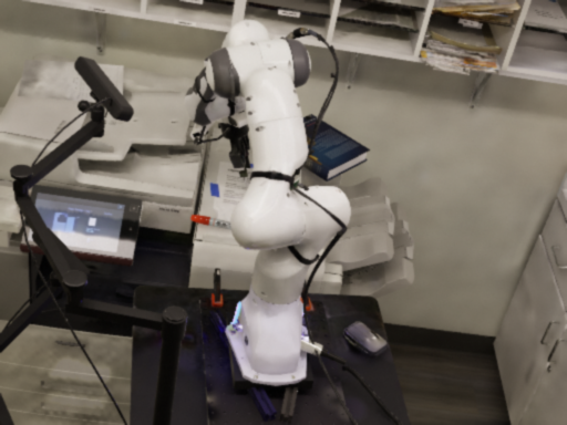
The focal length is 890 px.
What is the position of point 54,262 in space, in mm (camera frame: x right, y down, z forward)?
(-363, 80, 1415)

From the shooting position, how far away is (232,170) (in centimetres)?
258.7

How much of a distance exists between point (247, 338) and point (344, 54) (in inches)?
47.38

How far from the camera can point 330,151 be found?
105.26 inches

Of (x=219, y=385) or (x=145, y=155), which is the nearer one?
(x=219, y=385)

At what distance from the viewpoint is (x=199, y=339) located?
6.646 feet

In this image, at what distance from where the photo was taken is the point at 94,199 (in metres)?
2.309

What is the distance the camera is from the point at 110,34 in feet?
9.110

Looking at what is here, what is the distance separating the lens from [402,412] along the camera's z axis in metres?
1.955

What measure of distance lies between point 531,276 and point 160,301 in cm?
162.9

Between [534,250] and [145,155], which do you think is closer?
[145,155]

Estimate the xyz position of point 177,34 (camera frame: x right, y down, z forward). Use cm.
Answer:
(-32.9, -55.3, 277.1)

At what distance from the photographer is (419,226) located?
3.202 metres

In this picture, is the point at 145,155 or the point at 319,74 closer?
the point at 145,155

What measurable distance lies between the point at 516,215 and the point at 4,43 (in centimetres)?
182.2

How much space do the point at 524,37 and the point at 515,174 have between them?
55.2cm

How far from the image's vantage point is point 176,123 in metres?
2.486
